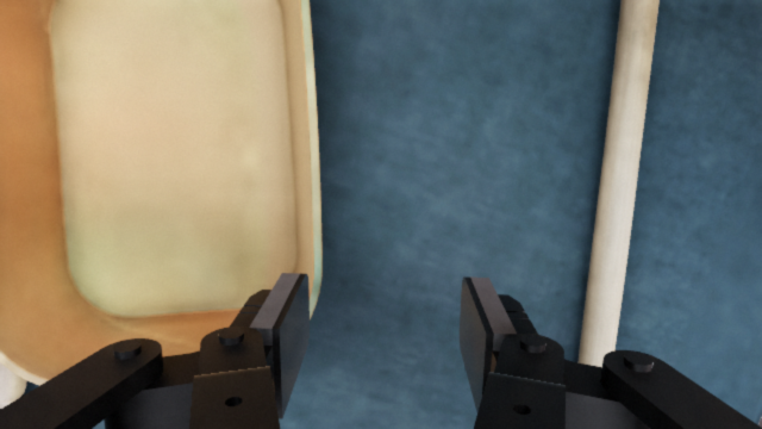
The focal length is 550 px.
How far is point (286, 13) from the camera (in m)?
0.21
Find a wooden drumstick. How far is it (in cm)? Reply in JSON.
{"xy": [632, 81], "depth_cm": 23.0}
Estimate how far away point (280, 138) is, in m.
0.23
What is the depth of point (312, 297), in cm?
18.9
